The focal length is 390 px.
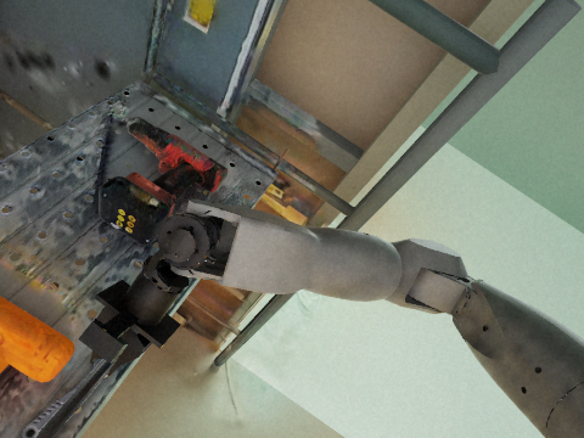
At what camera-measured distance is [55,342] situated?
1.498ft

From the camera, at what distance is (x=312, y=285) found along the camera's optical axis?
1.770 ft

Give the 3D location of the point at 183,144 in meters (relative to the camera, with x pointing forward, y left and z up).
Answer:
(0.728, 0.207, 0.142)

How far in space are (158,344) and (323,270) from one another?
229 millimetres

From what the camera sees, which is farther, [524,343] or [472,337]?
[472,337]

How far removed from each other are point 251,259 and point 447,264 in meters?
0.342

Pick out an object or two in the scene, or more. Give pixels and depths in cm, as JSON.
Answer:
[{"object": "grey utility knife handle", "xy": [40, 424], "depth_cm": 44.4}]

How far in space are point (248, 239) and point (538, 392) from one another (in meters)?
0.365

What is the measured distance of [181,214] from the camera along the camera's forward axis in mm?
440

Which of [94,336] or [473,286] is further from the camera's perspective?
[473,286]

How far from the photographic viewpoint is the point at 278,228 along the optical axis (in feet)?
1.582

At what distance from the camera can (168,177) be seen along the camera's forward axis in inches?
26.62

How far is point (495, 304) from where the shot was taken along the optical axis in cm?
57.3

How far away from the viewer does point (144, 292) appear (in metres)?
0.459

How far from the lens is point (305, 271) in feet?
1.707

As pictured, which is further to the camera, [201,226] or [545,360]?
[545,360]

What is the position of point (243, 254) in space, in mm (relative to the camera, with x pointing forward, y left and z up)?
(475, 59, -44)

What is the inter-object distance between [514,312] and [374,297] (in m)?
0.177
